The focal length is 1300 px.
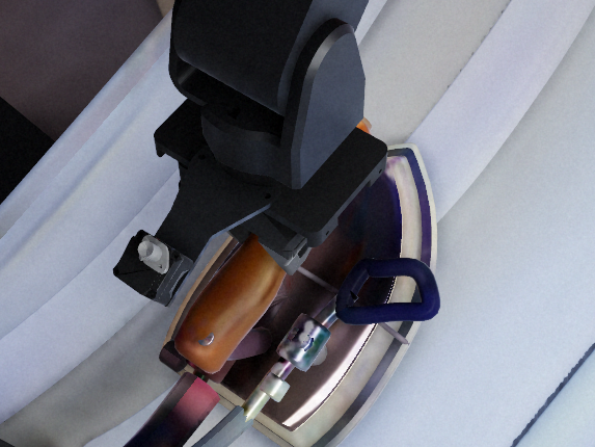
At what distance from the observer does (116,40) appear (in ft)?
5.846

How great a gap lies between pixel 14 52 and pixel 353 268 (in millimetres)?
1193

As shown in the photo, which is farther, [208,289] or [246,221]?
[208,289]

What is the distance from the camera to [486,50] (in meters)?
0.829

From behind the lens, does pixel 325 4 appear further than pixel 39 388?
No

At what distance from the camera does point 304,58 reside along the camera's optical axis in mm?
550

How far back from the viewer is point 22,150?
1468 millimetres

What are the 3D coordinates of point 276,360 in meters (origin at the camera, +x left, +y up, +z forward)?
(0.012, -0.080, 0.759)

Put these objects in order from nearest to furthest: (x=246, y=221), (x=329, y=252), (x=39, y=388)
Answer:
(x=246, y=221)
(x=329, y=252)
(x=39, y=388)

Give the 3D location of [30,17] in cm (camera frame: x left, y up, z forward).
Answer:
(37.7, 29.2, 182.6)

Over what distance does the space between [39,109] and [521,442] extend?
117.0cm

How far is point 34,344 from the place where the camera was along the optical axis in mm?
840

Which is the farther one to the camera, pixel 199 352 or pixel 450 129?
pixel 450 129

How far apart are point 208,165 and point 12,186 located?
0.870m

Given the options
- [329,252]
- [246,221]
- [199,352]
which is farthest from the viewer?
[329,252]

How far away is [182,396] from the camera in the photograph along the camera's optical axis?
0.732m

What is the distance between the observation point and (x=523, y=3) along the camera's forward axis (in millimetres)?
832

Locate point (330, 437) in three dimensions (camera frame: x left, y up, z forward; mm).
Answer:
(-19, -125, 766)

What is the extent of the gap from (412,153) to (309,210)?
203 millimetres

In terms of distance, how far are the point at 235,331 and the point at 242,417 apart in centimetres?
5.7

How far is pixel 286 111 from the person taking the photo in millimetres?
567

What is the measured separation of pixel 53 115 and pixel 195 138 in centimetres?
116.3

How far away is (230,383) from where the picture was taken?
2.510 feet
